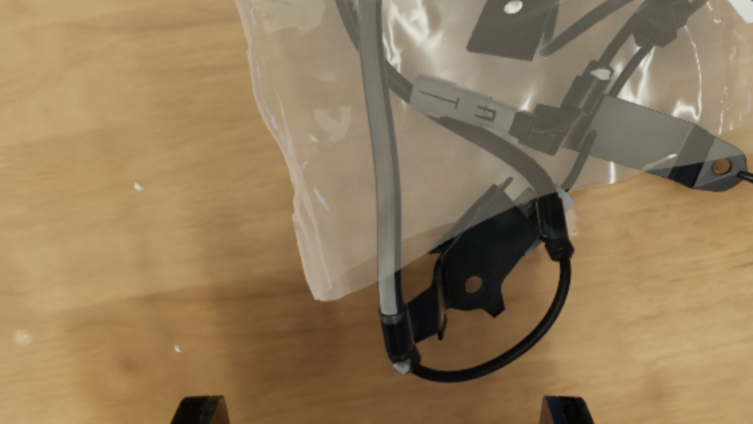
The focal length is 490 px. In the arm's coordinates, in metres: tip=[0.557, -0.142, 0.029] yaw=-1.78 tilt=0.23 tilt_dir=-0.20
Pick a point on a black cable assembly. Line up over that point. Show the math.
Black cable assembly: pixel (491, 246)
Where the gripper would land: (396, 288)
Error right in the picture ≈ 0.033 m
Error up in the picture ≈ 0.004 m
Picture right, in the arm's axes = (cos(yaw), sin(yaw)) = (cos(-1.78), sin(-1.78)) = (-0.208, -0.978)
Picture up, in the arm's axes = (-sin(yaw), cos(yaw)) = (0.978, -0.208)
Move = error right · picture right + error up · picture up = 0.033 · (-0.208, -0.978) + 0.004 · (0.978, -0.208) = (-0.003, -0.033) m
Goal = tip + move = (0.557, -0.142) + (-0.003, -0.033) = (0.554, -0.175) m
Length of the move = √((-0.003)² + (-0.033)²) = 0.033 m
Lined up before the move (within 0.02 m)? 0.033 ≥ 0.02, so no
